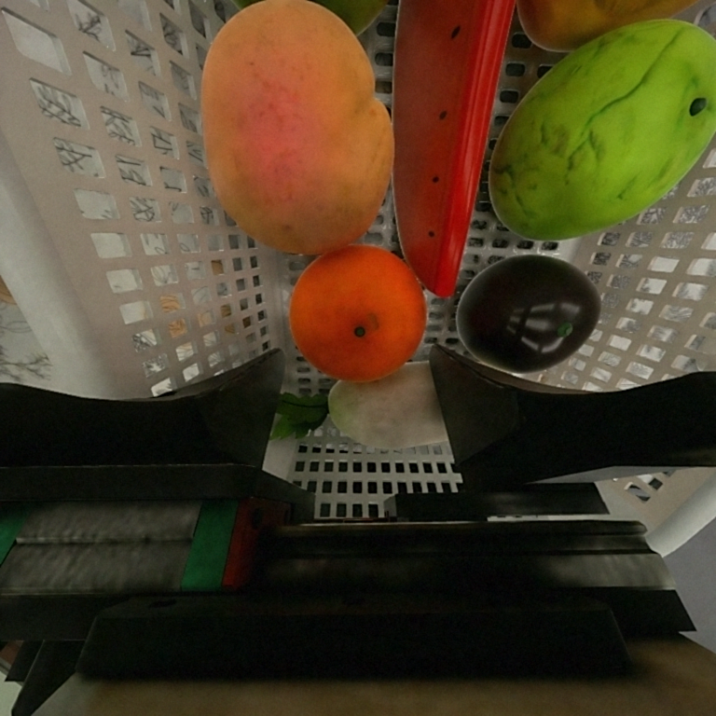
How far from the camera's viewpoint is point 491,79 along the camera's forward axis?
0.254 feet

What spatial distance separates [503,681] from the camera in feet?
0.065

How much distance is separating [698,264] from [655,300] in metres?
0.104

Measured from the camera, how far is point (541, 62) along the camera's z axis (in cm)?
11.8

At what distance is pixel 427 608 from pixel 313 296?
0.351 ft

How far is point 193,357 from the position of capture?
10.9cm

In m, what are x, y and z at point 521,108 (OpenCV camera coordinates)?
(0.066, -0.101, 0.099)

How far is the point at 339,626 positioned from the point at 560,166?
0.139 meters

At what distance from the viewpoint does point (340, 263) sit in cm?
11.0

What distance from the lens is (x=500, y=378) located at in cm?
8.8

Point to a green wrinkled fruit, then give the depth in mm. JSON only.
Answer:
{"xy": [555, 169], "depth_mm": 91}

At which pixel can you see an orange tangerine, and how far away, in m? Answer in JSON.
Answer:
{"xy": [351, 316], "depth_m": 0.113}

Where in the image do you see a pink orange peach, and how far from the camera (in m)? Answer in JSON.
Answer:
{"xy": [264, 158], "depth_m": 0.073}

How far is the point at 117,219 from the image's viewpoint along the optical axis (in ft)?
0.247

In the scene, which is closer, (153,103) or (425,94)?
(425,94)

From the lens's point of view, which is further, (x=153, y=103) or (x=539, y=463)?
(x=153, y=103)

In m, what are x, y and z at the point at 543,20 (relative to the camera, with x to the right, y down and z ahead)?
(0.067, -0.121, 0.088)

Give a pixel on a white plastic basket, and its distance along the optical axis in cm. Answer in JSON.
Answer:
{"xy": [76, 305], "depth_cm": 6.9}

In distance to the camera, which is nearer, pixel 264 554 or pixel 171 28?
pixel 264 554

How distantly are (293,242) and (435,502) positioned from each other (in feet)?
0.337

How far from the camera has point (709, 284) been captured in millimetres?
107

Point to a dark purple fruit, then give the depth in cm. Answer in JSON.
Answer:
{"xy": [540, 291], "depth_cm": 10.9}
